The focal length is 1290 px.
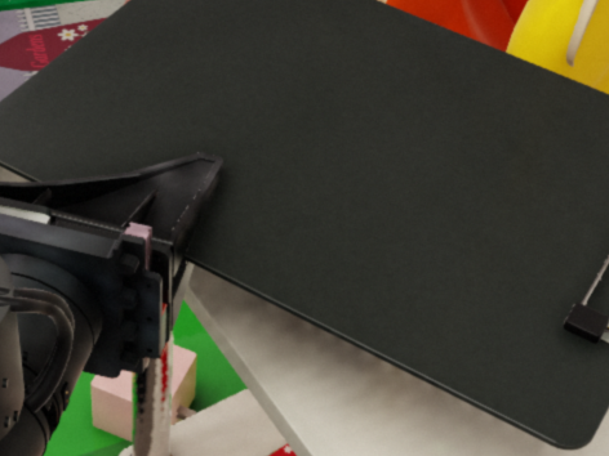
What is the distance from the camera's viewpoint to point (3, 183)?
53.6 cm

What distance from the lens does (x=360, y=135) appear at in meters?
0.615

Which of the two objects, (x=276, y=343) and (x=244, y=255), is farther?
(x=276, y=343)

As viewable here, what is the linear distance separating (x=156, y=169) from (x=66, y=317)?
0.478 feet

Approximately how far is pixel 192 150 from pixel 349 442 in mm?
151

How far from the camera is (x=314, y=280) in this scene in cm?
54.7

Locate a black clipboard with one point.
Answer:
(527,295)

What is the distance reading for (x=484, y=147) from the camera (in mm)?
616

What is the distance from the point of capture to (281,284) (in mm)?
543

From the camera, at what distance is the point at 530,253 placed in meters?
0.569

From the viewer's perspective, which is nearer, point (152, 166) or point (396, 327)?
point (396, 327)

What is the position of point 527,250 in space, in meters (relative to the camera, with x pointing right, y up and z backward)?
(0.098, -0.010, -0.570)

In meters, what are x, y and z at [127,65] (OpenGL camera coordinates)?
(-0.088, 0.081, -0.637)

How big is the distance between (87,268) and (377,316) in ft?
0.397

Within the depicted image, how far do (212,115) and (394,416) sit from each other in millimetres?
166

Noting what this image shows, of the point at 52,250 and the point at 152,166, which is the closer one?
the point at 52,250

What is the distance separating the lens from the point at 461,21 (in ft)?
2.968

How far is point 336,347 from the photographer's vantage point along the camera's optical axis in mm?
621
